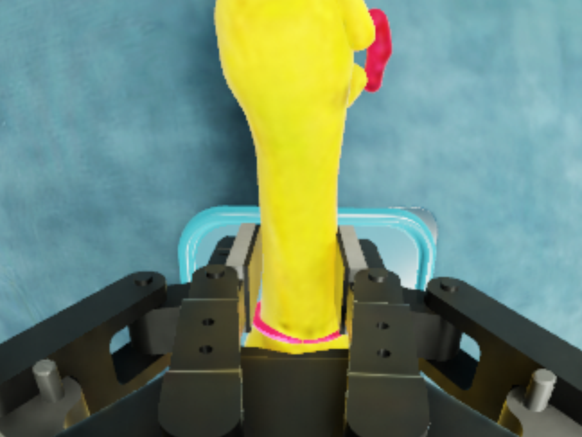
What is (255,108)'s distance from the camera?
0.408ft

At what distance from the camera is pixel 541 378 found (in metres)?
0.072

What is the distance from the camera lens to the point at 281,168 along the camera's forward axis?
13.2 centimetres

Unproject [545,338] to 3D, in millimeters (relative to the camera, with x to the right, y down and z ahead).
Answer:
(54, 27, 84)

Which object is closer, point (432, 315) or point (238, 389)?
point (238, 389)

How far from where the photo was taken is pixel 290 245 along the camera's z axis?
0.455 ft

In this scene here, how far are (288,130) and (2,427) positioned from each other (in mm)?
103

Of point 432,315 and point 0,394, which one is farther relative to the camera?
point 432,315

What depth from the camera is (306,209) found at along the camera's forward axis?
135 mm

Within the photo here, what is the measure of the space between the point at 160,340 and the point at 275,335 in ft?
0.156

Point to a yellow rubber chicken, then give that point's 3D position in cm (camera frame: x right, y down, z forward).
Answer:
(291, 38), at (0.0, -4.6, 11.0)

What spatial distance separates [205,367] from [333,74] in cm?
8.3

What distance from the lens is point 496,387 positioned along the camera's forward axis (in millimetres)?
88

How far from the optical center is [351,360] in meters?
0.074

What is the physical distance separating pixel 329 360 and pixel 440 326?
0.122ft

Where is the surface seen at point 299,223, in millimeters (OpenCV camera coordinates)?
(2, 2, 136)

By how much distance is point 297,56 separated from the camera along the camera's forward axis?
4.41 inches

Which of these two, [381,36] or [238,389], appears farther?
[381,36]
